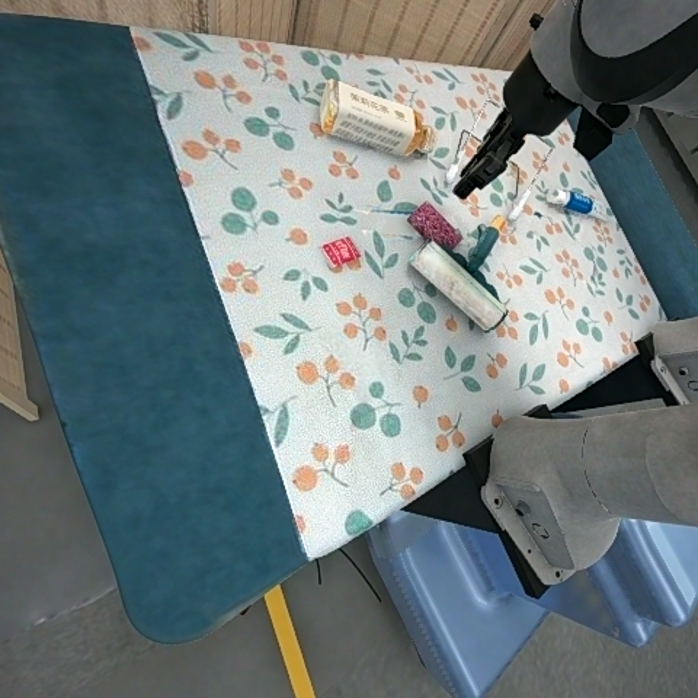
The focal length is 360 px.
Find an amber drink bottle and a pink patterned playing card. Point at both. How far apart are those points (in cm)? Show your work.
Amber drink bottle: pixel (375, 118), depth ≈ 54.3 cm
Pink patterned playing card: pixel (431, 223), depth ≈ 58.9 cm
Offset in the image plane ≈ 16.7 cm
Depth offset = 58.9 − 54.3 = 4.6 cm
Straight-line distance = √(offset in the image plane² + depth offset²) = √(16.7² + 4.6²) = 17.3 cm
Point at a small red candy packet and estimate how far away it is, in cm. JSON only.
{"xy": [333, 252], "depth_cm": 49.7}
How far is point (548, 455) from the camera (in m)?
0.425
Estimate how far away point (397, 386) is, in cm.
48.9
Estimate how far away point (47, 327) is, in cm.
34.8
